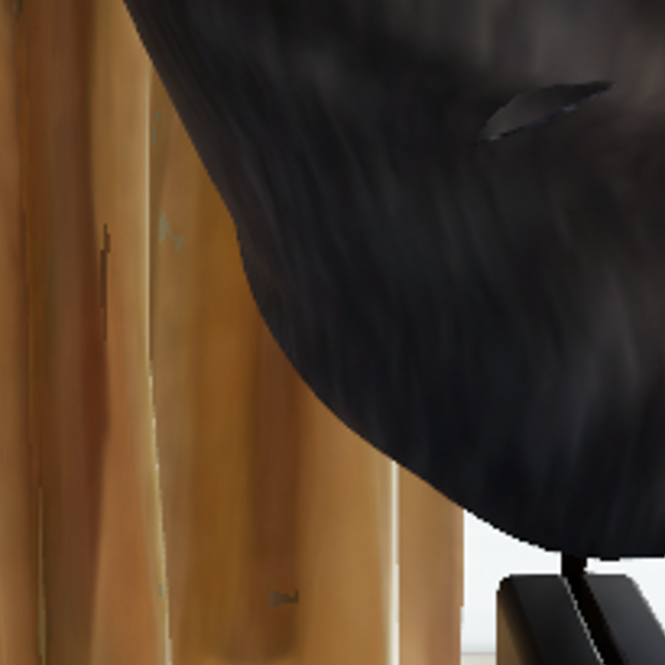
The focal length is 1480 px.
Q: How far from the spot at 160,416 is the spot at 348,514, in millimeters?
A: They're about 209 mm apart.
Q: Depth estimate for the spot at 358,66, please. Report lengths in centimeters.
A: 11.4 cm from the camera.
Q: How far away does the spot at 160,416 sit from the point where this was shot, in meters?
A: Maybe 1.002 m.
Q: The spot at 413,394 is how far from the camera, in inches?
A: About 5.0 in.
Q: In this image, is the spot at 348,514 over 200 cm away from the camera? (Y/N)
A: N
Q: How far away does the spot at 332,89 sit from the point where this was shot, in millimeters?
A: About 117 mm from the camera.
